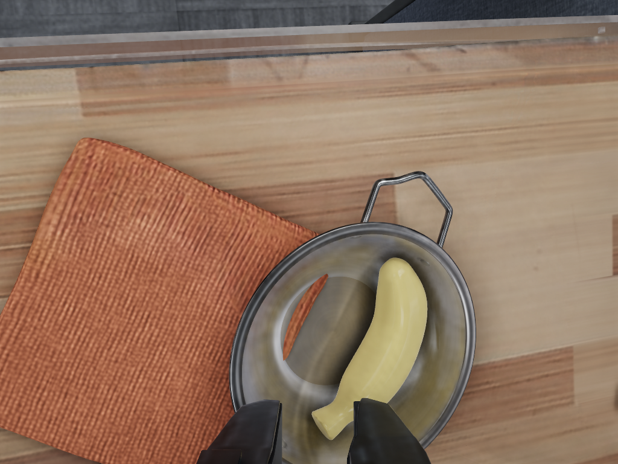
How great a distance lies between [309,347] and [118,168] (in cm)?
10.1

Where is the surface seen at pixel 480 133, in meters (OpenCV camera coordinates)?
(0.074, -0.043, 0.226)

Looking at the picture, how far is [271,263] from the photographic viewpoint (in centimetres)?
20.3

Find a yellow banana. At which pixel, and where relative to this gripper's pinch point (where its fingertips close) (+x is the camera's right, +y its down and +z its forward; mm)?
(406, 302), offset (34, -36, 33)

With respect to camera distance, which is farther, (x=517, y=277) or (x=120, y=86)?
(x=517, y=277)

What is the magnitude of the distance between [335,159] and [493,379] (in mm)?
127

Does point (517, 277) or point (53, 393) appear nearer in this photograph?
point (53, 393)

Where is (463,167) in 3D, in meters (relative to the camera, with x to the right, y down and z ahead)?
(0.067, -0.028, 0.226)

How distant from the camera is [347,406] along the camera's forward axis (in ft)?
0.667

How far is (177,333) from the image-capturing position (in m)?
0.200

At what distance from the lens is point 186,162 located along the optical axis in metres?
0.199

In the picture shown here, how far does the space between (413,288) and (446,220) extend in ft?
0.094

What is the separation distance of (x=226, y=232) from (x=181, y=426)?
77 millimetres

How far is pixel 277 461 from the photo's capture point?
0.476ft

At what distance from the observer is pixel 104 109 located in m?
0.189

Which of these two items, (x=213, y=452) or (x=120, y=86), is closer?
(x=213, y=452)

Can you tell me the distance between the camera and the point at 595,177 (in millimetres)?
243

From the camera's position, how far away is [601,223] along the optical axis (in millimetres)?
247
